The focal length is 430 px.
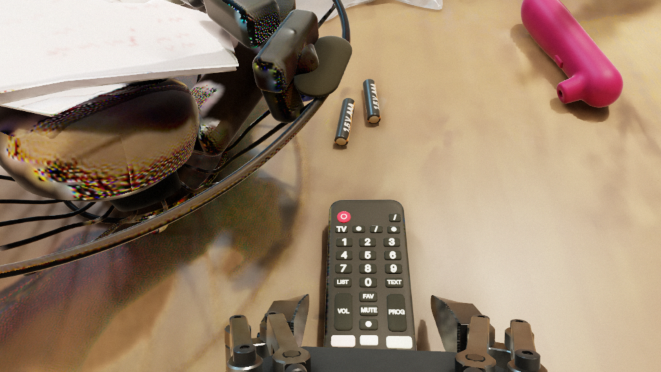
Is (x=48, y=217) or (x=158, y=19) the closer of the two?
(x=158, y=19)

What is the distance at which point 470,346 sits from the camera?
12.9 centimetres

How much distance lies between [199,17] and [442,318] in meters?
0.199

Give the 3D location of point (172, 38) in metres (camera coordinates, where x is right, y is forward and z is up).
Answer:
(-0.075, 0.206, 0.070)

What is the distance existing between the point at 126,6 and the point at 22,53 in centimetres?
5.7

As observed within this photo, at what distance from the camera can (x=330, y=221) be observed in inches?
10.20

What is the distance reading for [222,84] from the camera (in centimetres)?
23.9

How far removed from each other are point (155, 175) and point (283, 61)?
0.246ft

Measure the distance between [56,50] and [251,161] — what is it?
90 mm

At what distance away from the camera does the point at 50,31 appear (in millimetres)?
180

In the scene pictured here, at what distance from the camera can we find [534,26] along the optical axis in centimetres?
36.8

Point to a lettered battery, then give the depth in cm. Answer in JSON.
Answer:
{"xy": [366, 86], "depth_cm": 34.7}

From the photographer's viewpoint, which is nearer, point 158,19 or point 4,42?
point 4,42

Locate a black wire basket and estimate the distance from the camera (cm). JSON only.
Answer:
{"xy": [99, 243], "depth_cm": 15.8}

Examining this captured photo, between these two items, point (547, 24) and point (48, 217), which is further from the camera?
point (547, 24)

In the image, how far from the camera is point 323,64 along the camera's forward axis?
8.45 inches

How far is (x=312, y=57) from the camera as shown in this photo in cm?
20.9

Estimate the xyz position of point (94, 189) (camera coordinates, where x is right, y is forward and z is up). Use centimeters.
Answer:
(-9.4, 17.2, -0.1)

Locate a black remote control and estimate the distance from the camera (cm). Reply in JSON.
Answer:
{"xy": [350, 320], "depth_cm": 22.0}

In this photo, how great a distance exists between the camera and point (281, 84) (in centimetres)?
19.8
